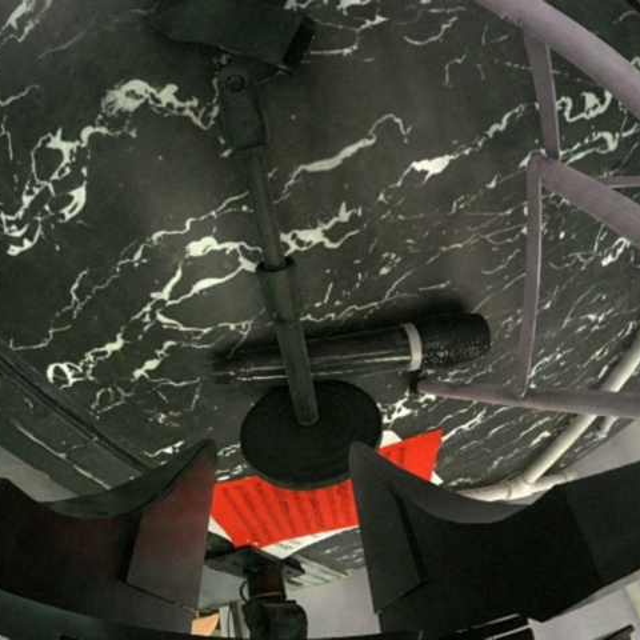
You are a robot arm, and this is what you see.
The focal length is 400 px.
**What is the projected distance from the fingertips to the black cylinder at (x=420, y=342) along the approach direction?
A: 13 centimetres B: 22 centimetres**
A

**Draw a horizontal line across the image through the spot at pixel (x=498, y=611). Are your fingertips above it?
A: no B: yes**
B

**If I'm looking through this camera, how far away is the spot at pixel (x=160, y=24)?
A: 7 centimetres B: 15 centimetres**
B

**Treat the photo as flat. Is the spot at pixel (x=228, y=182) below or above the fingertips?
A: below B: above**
B

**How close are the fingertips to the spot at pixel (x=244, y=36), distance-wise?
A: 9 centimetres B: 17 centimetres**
B

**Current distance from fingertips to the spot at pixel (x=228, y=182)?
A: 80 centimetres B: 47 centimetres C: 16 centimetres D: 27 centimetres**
C

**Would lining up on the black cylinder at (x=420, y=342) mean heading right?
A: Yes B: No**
A

